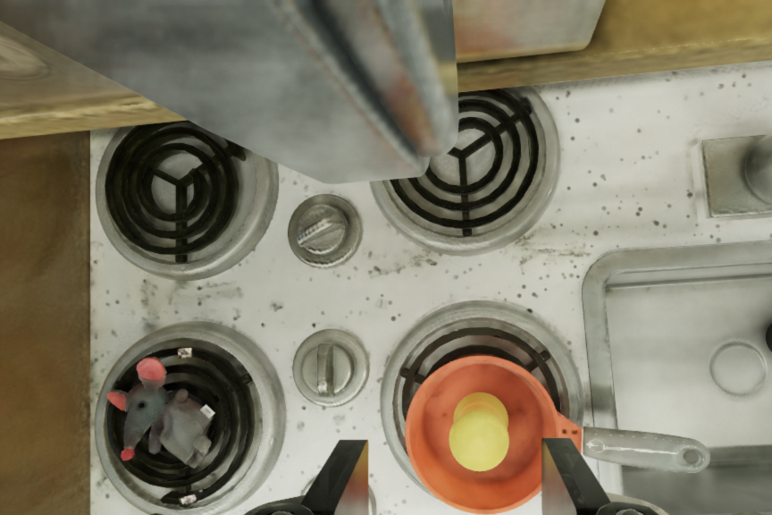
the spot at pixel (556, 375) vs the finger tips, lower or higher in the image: higher
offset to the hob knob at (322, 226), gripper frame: 8.8 centimetres to the left, then 7.7 centimetres up, then 19.3 centimetres forward
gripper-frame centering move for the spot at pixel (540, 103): 5.9 centimetres to the right, then 16.1 centimetres up
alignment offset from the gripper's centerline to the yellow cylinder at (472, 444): 1.0 centimetres to the right, then 4.2 centimetres down
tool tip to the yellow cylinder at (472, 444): 13.3 centimetres
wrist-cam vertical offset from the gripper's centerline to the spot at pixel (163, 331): 0.5 centimetres up
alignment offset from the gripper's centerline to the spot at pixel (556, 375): 6.7 centimetres to the right, then 2.0 centimetres down
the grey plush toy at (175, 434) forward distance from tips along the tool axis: 17.9 centimetres
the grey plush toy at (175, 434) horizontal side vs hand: left
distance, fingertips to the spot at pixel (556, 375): 19.9 centimetres
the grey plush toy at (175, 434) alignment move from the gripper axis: 17.7 centimetres to the left, then 5.6 centimetres down
